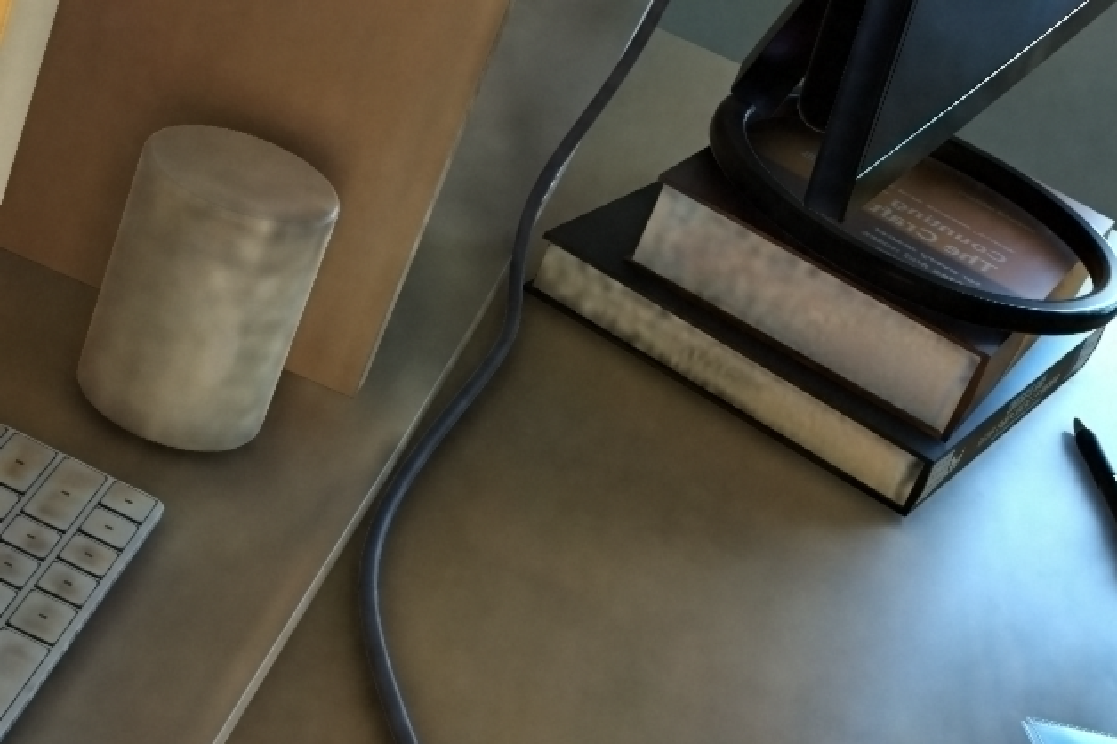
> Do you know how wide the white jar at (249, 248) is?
2.5 in
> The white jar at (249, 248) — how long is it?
4.2 in
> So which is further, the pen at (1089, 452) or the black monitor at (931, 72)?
The pen
